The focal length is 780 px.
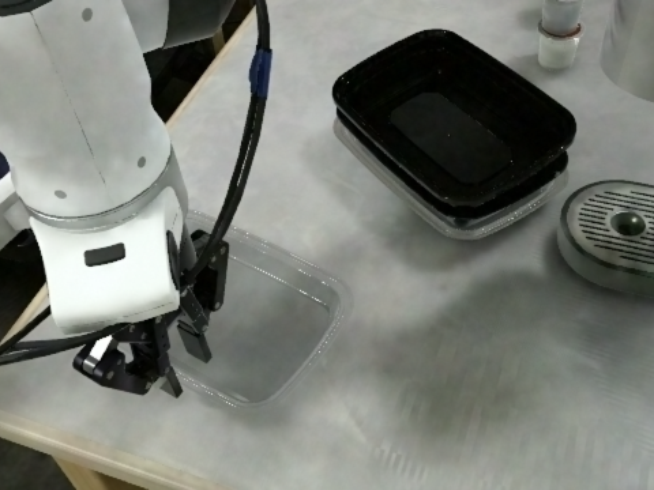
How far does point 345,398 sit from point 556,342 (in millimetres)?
178

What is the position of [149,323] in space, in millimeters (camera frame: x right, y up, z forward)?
(-118, -52, 512)

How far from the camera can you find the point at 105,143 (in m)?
0.38

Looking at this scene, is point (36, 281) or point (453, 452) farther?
point (36, 281)

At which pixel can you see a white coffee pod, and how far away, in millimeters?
[556, 57], 850 millimeters

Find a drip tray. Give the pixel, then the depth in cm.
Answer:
(630,230), 67.5 cm

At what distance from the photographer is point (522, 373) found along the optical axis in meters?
0.61

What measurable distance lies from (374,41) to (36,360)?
532mm

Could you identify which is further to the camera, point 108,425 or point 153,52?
point 153,52

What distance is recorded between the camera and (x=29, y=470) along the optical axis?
1.41 meters

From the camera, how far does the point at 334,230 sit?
0.73m

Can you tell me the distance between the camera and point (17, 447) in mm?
1443

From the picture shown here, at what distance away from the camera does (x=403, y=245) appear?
71.1 cm

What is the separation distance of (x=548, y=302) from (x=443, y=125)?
210 mm

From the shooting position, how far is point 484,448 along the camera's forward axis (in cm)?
57.4

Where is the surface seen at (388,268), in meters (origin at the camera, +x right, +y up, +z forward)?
(0.055, -0.021, 0.694)

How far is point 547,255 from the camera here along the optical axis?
691mm

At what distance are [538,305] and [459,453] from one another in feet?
0.51
